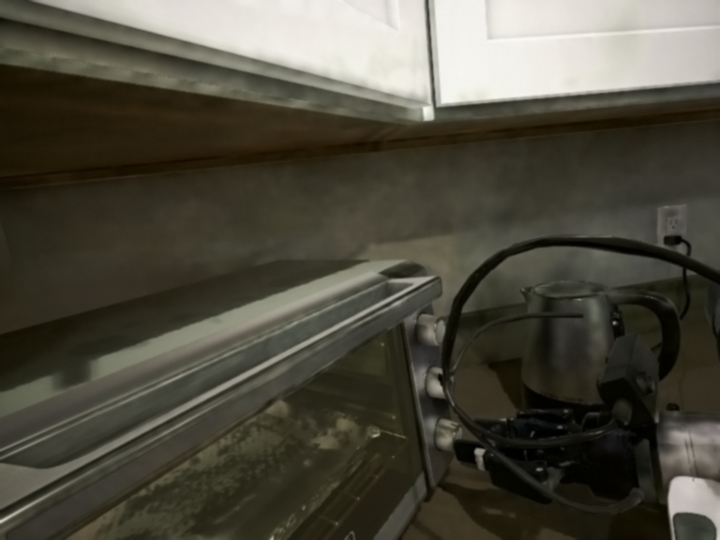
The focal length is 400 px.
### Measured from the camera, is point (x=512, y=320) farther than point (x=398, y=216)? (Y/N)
N.

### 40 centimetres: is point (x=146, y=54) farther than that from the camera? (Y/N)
N.

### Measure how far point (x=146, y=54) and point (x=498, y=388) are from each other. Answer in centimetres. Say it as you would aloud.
Sixty-nine centimetres.

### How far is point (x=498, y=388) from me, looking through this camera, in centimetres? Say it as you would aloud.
Seventy-one centimetres.

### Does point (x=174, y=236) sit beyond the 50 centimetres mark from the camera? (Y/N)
Y.

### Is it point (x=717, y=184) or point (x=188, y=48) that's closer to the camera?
Point (x=188, y=48).

